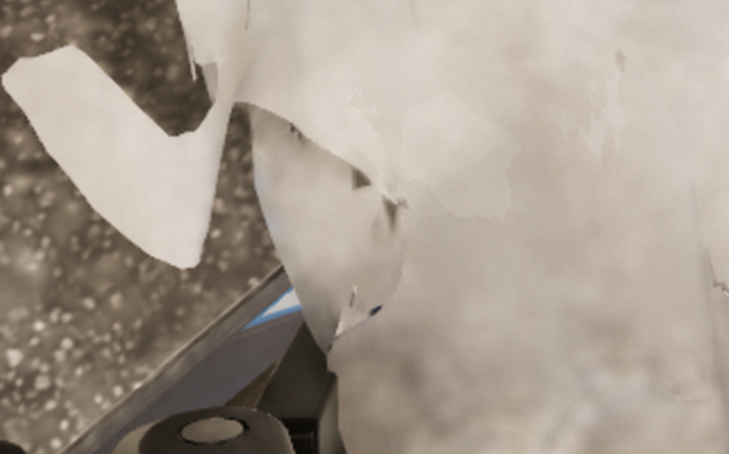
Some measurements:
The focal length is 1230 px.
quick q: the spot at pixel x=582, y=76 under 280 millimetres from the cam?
Yep
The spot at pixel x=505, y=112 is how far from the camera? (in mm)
130 millimetres
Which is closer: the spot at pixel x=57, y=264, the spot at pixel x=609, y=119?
The spot at pixel x=609, y=119
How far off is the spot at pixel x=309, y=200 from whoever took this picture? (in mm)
135 millimetres
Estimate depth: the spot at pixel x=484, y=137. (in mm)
128 millimetres
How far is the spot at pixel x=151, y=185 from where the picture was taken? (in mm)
108 millimetres
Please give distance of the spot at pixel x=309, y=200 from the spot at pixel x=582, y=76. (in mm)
33 millimetres
